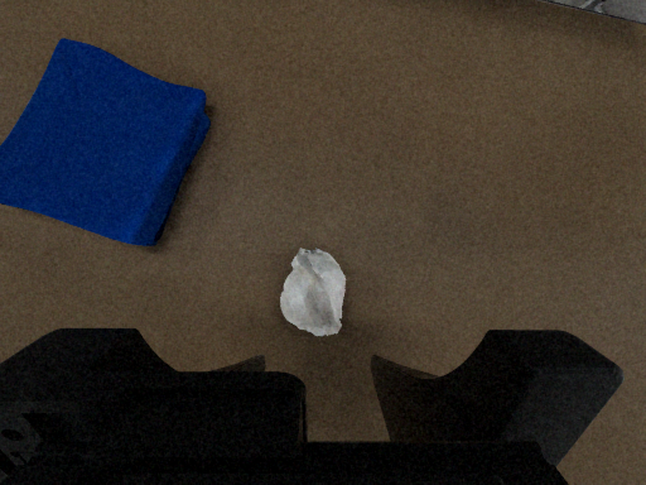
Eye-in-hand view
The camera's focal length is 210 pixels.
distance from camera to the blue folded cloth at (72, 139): 22.6 centimetres.
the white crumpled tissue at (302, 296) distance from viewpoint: 20.7 centimetres.
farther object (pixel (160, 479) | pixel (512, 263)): Pixel (512, 263).
